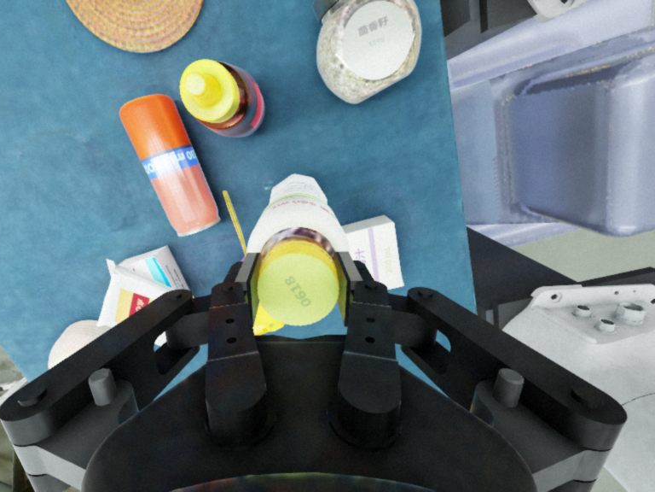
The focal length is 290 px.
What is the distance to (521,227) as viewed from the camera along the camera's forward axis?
2.633ft

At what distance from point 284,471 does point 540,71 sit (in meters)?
0.591

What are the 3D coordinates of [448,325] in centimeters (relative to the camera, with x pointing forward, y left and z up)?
(9.6, -3.5, -2.4)

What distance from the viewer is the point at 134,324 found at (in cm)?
8.4

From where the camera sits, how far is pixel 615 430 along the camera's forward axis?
67mm

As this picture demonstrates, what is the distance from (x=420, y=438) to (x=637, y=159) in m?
0.462

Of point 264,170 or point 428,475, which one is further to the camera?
point 264,170

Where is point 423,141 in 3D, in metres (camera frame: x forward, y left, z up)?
(0.364, -0.107, 0.122)

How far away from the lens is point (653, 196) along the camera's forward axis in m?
0.389

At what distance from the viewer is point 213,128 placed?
23.1 cm

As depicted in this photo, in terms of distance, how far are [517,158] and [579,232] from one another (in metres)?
0.988

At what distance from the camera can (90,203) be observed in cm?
33.5

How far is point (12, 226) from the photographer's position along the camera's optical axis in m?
0.331

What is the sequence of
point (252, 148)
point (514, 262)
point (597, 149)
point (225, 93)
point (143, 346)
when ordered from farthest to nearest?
point (514, 262) > point (597, 149) > point (252, 148) > point (225, 93) > point (143, 346)

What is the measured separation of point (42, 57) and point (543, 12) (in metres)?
0.523

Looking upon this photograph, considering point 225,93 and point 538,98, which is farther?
point 538,98

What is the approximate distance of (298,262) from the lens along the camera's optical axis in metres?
0.132
